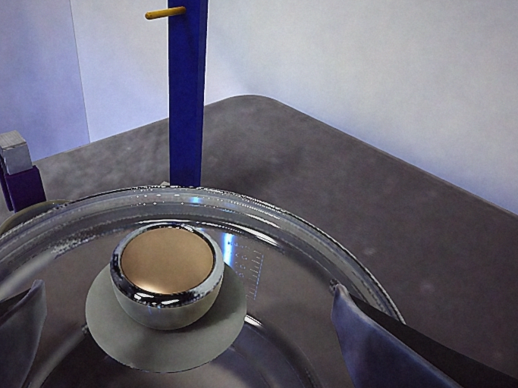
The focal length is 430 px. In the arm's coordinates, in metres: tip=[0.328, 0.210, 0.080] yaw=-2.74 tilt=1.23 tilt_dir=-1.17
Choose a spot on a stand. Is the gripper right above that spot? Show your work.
Stand: pixel (188, 57)
Where the gripper would land: (188, 385)
Offset right in the picture: about -0.001 m
Offset up in the picture: about 0.283 m
Picture right, in the arm's axes = (cos(yaw), sin(yaw)) = (cos(-2.74), sin(-2.74)) = (-0.920, -0.391)
Picture up, in the arm's axes = (-sin(yaw), cos(yaw)) = (0.391, -0.920)
Move = offset right * picture right + offset up * picture up = -0.001 * (-0.920, -0.391) + 0.283 * (0.391, -0.920) = (0.112, -0.260) m
Target = tip + move = (0.328, 0.210) + (0.112, -0.260) = (0.440, -0.050) m
Length of the move = sqrt(0.112^2 + (-0.260)^2) = 0.283 m
Lined up (within 0.02 m)? 0.283 >= 0.02, so no
